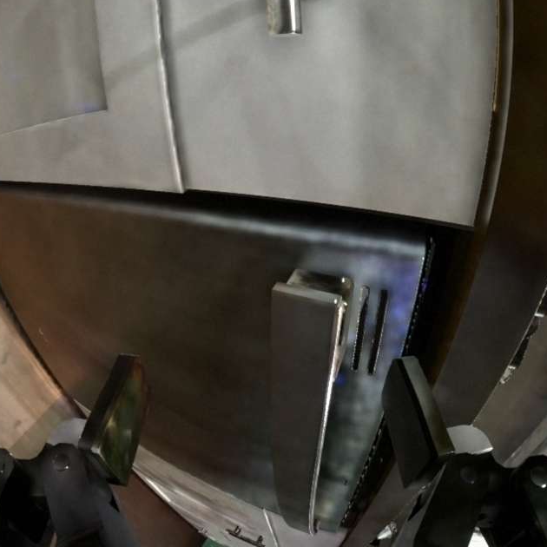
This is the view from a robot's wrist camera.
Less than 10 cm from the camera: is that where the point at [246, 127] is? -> No.
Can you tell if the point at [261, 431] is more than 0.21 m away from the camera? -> Yes.
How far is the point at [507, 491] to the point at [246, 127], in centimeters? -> 17.8
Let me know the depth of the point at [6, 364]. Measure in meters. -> 0.679
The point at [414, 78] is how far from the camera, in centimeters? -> 11.4
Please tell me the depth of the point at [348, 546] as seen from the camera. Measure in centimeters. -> 49.9
